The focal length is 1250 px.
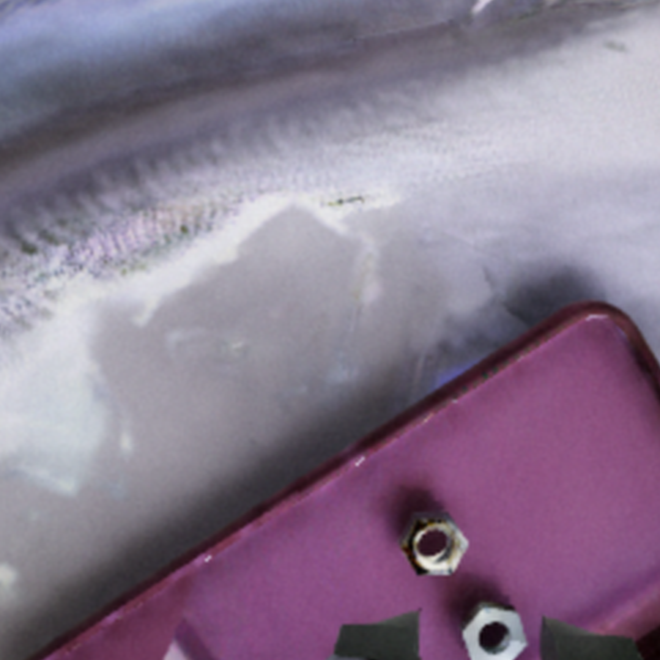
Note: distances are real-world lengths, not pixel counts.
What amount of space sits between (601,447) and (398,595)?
2.19 inches

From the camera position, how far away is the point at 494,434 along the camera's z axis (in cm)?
27.2

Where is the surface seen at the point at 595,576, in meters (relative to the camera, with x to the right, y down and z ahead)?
(0.060, 0.055, 0.275)

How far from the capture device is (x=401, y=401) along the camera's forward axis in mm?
274

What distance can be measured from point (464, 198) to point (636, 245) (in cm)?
4.0

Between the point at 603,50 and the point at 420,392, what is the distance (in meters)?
0.081

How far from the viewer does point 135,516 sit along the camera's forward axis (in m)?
0.273

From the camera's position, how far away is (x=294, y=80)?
25.7cm

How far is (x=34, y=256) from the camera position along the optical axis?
25.5cm

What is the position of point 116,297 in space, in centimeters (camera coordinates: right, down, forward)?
(-4.5, -0.7, 26.7)

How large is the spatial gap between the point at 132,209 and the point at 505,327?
0.083m

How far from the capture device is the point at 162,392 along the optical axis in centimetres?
27.1

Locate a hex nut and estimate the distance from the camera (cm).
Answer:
(497, 612), 26.8 cm

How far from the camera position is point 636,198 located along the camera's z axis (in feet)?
0.896

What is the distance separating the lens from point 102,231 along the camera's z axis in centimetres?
25.6
